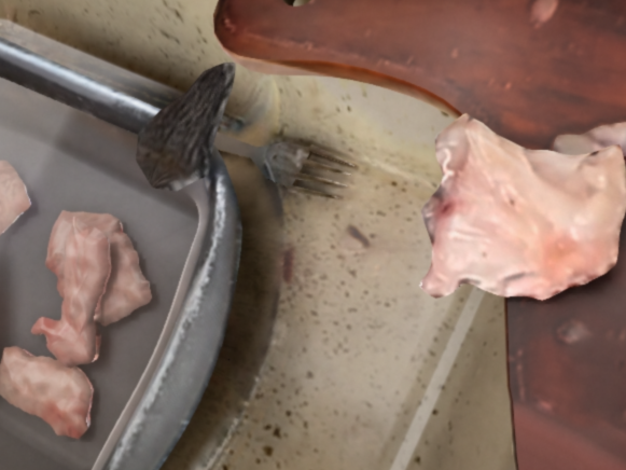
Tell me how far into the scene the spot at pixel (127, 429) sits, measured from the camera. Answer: Roughly 0.299 meters.
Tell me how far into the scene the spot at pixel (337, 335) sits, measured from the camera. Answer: Roughly 0.343 meters.
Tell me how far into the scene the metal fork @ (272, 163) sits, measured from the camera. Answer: Roughly 0.366 meters.
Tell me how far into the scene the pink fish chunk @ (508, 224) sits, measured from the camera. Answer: Roughly 0.194 meters.
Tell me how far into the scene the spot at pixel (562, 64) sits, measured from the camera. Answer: Roughly 0.207 meters.
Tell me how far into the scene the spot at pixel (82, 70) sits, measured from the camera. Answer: Roughly 0.426 meters.
